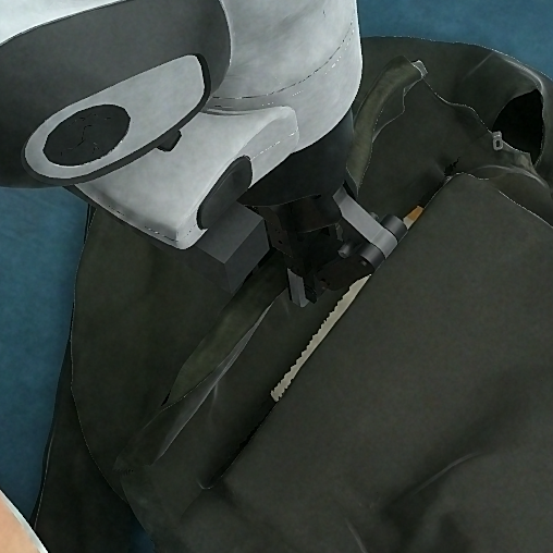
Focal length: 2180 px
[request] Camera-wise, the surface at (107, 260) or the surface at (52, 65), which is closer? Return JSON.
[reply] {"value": "surface at (52, 65)"}
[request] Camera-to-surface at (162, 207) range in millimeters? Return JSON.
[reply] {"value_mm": 830}
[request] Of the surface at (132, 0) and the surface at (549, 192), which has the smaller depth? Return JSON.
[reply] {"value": "surface at (132, 0)"}
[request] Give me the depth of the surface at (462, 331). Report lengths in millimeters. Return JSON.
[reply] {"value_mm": 1144}
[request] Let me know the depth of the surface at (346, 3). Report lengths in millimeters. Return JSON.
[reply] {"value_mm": 828}
